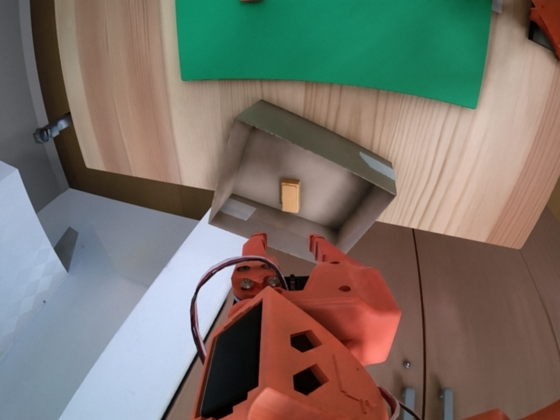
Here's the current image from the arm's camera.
What's the z-distance of the beige toy brick @ (289, 190) from the camera?
[A] 440 millimeters
[B] 254 millimeters
[C] 147 millimeters
[B]
What's the z-distance of point (492, 367) from the camera?
[A] 192 millimeters
[B] 290 millimeters
[B]
What's the z-distance of point (169, 79) from the camera?
[A] 482 millimeters
[B] 235 millimeters
[C] 115 millimeters
[B]
